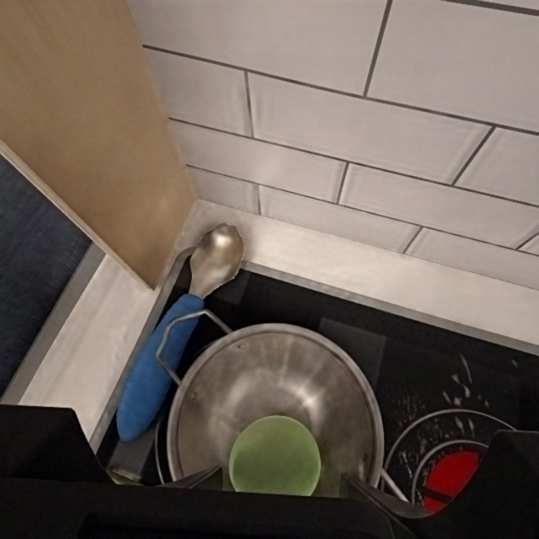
State the up/down offset of pixel (213, 168) from the gripper's pointing line in the gripper frame. Give it in m. Round it. Leave out the unit. Count up as positive. 0.11
distance from camera to pixel (102, 81)? Give it in m. Round it. Leave out the unit. 0.14
How much higher or lower than the tool line is pixel (102, 81), as seen by the wrist camera? Give it in m. Round it. Leave out the unit. Count up as positive. 0.15
